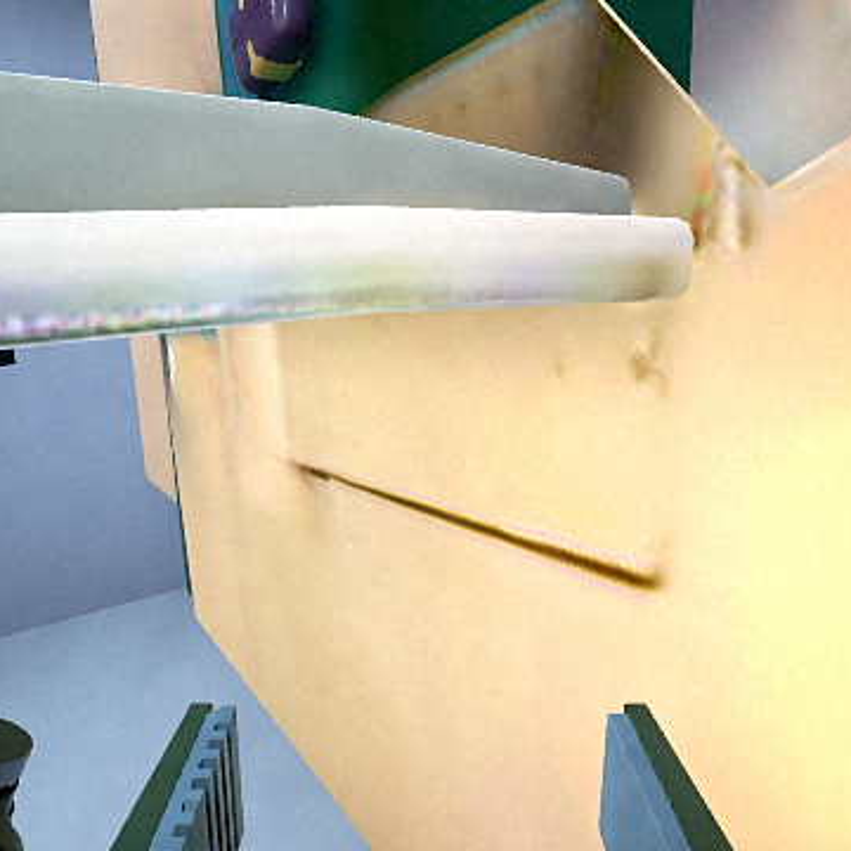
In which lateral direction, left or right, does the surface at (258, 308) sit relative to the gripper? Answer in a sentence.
To grasp the surface at (258, 308), the jaws have to slide left.
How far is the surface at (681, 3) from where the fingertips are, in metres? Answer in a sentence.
Distance from the claw tips to the surface at (681, 3) is estimated at 0.298 m.
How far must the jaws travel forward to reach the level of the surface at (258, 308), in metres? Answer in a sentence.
The approach depth from the fingertips to the surface at (258, 308) is about 0.059 m.
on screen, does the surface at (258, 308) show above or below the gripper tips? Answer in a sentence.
The surface at (258, 308) appears above the gripper tips in the picture.
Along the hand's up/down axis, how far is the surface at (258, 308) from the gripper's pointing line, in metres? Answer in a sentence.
To bring the jaws onto the surface at (258, 308) vertically in the wrist view, the gripper should travel 0.070 m up.
